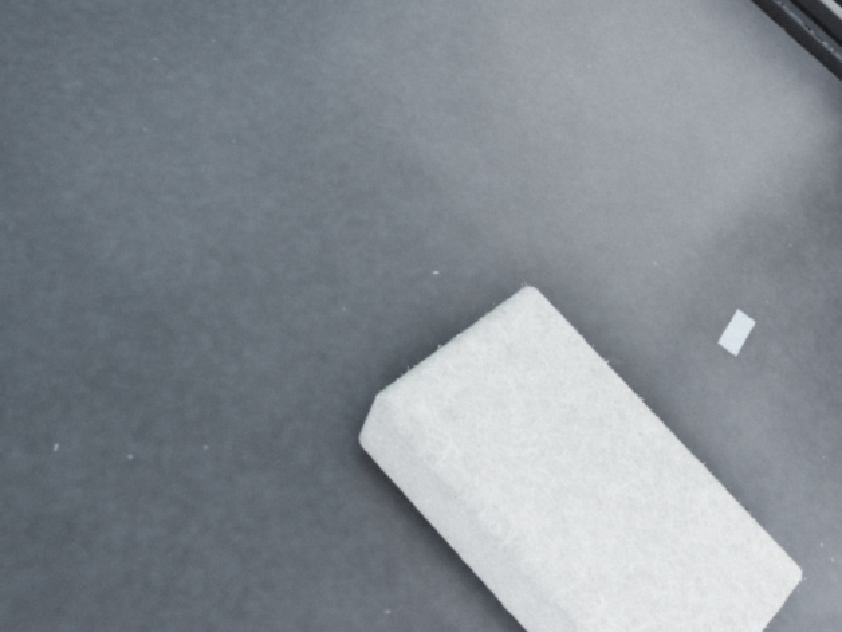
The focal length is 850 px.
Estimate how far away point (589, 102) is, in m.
0.315
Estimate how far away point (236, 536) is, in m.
0.207
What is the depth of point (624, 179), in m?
0.304
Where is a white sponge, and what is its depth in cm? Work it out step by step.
Pixel: (641, 556)
Endpoints: (496, 596), (674, 435)
Apparent span = √((674 − 496)² + (596 − 435)²) = 240 px
True span ≈ 6.2 cm
Distance = focal length × true span ÷ apparent span = 850 × 6.2 ÷ 240 = 22.0 cm
